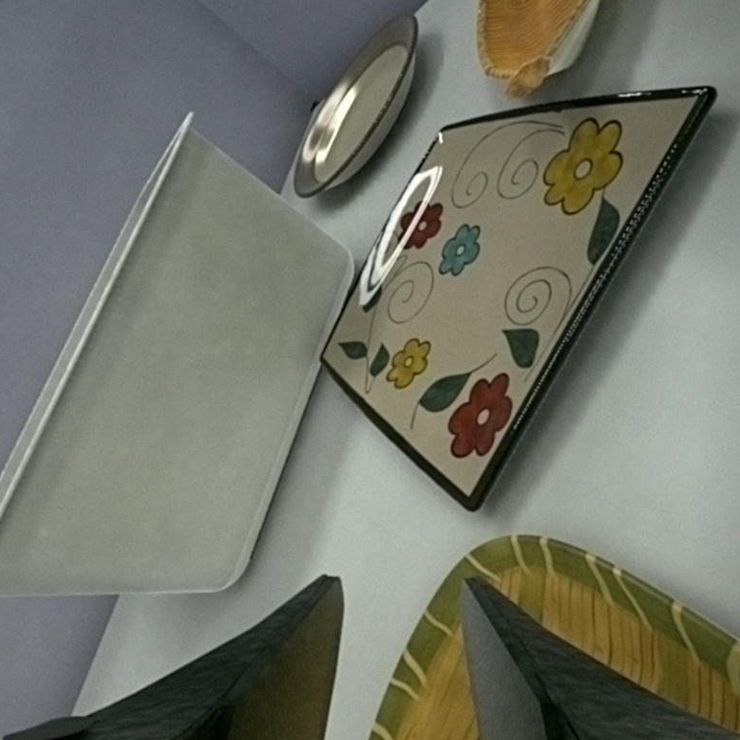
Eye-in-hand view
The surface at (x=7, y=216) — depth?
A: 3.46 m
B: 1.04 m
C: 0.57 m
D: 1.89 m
C
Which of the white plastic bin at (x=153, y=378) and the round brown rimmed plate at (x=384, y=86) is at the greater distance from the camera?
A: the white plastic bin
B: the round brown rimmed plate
B
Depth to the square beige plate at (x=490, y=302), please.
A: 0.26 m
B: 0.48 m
A
